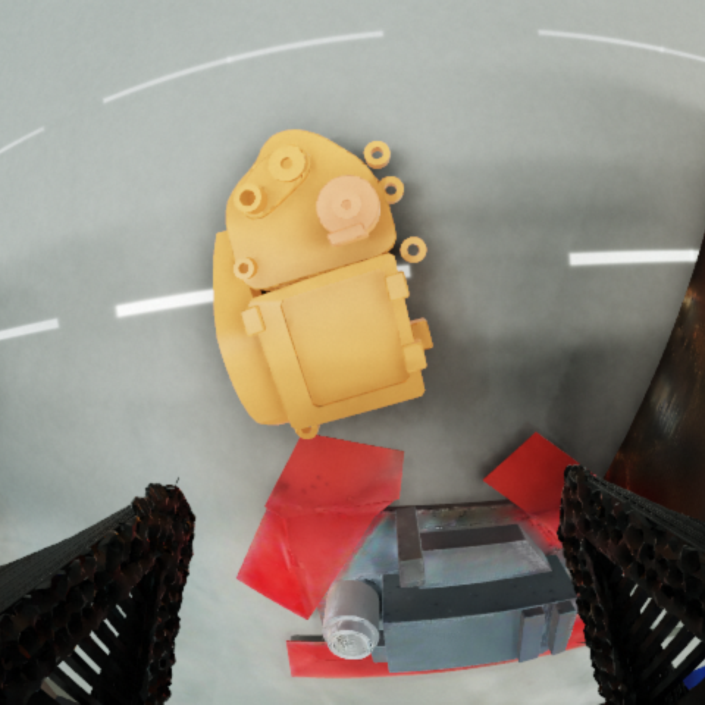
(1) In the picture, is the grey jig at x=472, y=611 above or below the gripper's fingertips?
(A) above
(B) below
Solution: B
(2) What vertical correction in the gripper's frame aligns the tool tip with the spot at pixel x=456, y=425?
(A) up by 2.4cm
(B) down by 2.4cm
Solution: B
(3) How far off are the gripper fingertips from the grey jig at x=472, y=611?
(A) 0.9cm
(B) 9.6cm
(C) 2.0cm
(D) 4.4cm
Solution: B
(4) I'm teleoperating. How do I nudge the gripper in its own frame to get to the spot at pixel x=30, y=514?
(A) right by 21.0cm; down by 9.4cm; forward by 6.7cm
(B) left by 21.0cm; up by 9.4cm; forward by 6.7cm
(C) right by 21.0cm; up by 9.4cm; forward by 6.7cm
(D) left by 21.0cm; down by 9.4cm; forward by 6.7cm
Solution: D
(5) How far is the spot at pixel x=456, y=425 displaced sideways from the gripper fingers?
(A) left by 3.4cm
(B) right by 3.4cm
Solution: B
